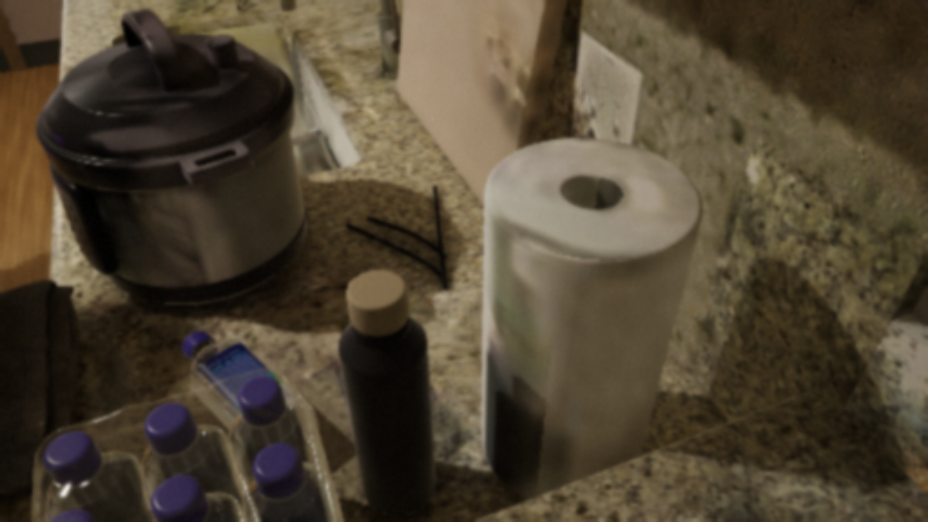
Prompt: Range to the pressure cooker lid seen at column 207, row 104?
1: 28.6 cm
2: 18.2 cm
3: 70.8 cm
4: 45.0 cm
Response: 3

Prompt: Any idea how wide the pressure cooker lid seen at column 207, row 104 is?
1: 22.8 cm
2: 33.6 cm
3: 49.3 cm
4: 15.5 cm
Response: 1

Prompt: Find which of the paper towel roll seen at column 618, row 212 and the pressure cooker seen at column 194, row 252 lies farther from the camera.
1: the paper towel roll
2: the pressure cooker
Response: 2

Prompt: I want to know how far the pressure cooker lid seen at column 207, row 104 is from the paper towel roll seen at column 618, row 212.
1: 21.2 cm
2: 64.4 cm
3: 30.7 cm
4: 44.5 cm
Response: 4

